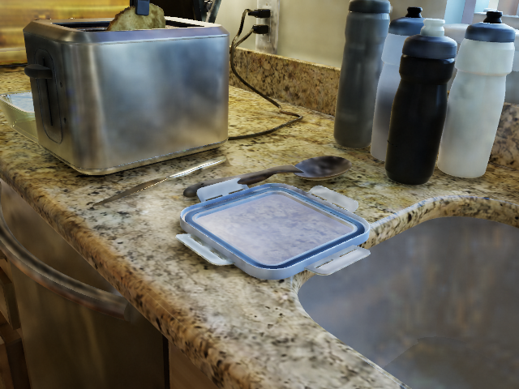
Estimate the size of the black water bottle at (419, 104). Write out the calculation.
True size ≈ 22.4 cm
Endpoints: (406, 184), (434, 18)
Size in pixels = √((434 - 406)² + (184 - 18)²) = 168 px
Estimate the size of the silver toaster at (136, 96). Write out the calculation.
True size ≈ 28.3 cm
Endpoints: (32, 99), (228, 94)
Size in pixels = √((228 - 32)² + (99 - 94)²) = 196 px
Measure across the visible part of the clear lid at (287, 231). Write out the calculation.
True size ≈ 21.0 cm
Endpoints: (180, 222), (367, 239)
Size in pixels = √((367 - 180)² + (239 - 222)²) = 188 px
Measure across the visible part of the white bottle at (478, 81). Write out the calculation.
True size ≈ 23.6 cm
Endpoints: (456, 176), (496, 11)
Size in pixels = √((496 - 456)² + (176 - 11)²) = 170 px
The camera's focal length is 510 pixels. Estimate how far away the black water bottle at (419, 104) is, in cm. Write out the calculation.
Depth = focal length · true size / size in pixels = 510 · 22.4 / 168 = 68.0 cm
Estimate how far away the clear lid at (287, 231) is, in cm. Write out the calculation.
Depth = focal length · true size / size in pixels = 510 · 21.0 / 188 = 57.0 cm
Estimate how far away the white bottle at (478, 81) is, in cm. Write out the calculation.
Depth = focal length · true size / size in pixels = 510 · 23.6 / 170 = 70.8 cm
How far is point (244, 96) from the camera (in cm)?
121.2
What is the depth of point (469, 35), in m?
0.707
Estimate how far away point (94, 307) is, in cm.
60.9
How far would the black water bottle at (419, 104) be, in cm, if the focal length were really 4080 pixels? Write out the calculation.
Depth = focal length · true size / size in pixels = 4080 · 22.4 / 168 = 544.0 cm
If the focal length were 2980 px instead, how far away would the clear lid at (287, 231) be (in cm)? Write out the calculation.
Depth = focal length · true size / size in pixels = 2980 · 21.0 / 188 = 332.9 cm
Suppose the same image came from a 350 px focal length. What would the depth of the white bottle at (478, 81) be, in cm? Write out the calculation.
Depth = focal length · true size / size in pixels = 350 · 23.6 / 170 = 48.6 cm
